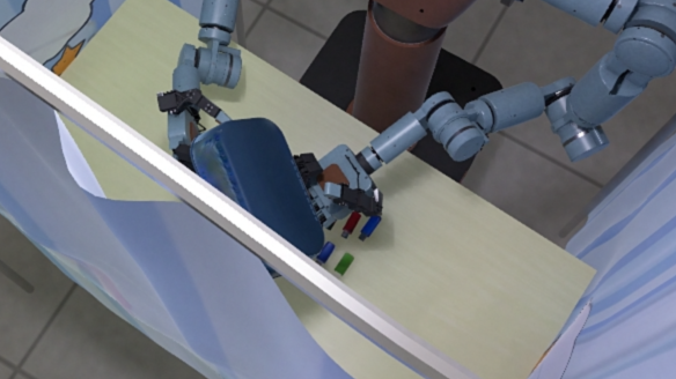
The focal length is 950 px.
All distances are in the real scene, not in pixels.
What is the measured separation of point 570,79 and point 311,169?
0.483 m

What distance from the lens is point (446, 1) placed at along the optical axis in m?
1.502

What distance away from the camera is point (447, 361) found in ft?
1.747

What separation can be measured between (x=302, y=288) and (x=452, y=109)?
1050 millimetres

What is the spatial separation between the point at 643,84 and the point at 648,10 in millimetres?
124

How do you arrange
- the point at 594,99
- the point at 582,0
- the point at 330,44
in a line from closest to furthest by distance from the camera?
the point at 582,0 → the point at 594,99 → the point at 330,44

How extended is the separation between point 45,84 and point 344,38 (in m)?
1.867

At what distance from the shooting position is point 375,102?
203.1 cm

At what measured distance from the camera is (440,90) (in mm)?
2367

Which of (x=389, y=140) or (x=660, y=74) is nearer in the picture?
(x=660, y=74)

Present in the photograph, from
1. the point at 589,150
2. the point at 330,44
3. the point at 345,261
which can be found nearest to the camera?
the point at 589,150

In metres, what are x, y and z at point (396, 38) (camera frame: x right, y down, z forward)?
(0.108, -0.280, 1.757)

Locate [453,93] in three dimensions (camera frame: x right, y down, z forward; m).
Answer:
(0.287, -0.241, 2.367)

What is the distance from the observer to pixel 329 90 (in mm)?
2355

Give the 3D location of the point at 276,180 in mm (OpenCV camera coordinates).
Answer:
(-96, -13, 1467)

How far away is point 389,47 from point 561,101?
34.2cm

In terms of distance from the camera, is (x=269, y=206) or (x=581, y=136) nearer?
(x=269, y=206)

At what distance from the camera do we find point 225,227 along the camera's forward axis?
55.3cm

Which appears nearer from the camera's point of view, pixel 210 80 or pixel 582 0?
pixel 582 0

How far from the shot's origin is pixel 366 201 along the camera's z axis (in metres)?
1.546

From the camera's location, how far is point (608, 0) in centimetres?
138.5

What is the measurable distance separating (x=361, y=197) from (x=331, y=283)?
99.3cm

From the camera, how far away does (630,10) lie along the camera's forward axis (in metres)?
1.385
